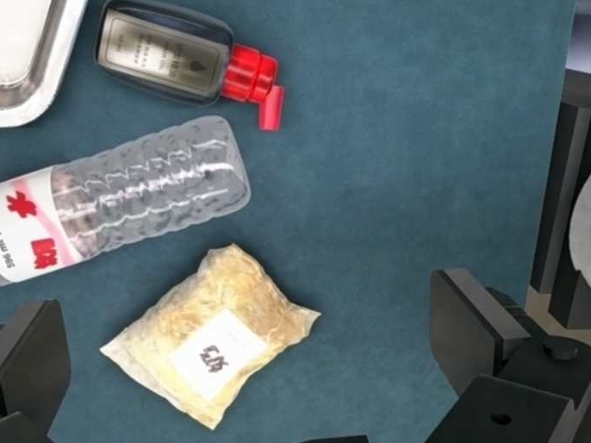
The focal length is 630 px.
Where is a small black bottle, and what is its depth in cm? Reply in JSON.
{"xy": [169, 34], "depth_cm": 35.2}
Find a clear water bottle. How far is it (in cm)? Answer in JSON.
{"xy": [125, 176], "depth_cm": 35.7}
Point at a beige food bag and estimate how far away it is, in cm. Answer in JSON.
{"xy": [229, 284], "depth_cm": 41.2}
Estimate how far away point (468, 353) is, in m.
0.124
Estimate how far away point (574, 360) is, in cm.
10.0
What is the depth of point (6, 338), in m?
0.121
